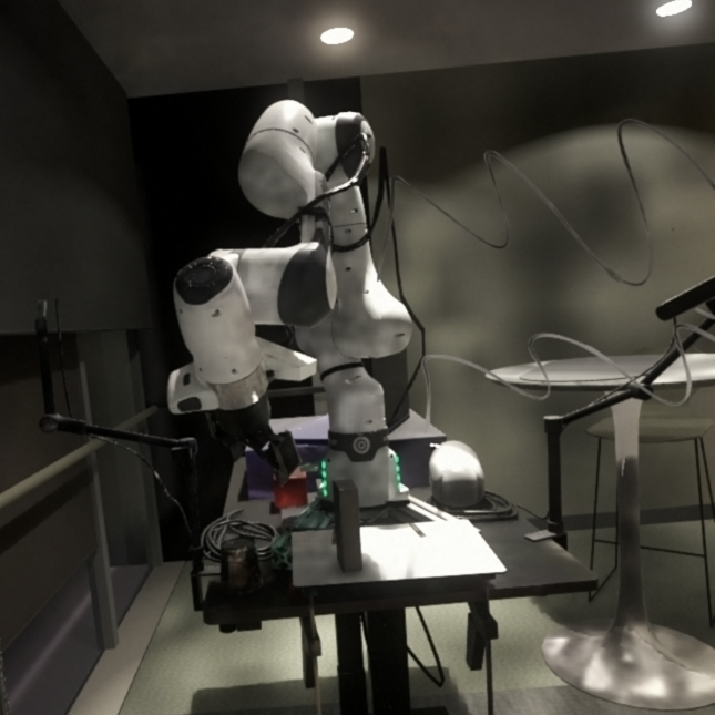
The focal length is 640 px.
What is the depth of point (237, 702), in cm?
225.4
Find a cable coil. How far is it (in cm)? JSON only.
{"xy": [215, 552], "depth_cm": 115.1}
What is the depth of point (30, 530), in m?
2.045
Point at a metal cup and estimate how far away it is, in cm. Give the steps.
Location: (236, 565)
Edges: (241, 536), (241, 593)
Span in pixels = 593 − 536 = 57 px
Physical span ≈ 9.2 cm
Depth = focal length × physical span / span in pixels = 640 × 9.2 / 57 = 103.3 cm
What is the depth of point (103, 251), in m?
2.675
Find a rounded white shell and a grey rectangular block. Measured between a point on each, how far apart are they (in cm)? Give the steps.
Rounded white shell: at (455, 460), depth ≈ 133.1 cm
Grey rectangular block: at (348, 554), depth ≈ 91.0 cm
Difference in the image plane ≈ 27.8 cm
Depth difference = 133.1 − 91.0 = 42.1 cm
Distance = √(difference in the image plane² + depth difference²) = √(27.8² + 42.1²) = 50.5 cm
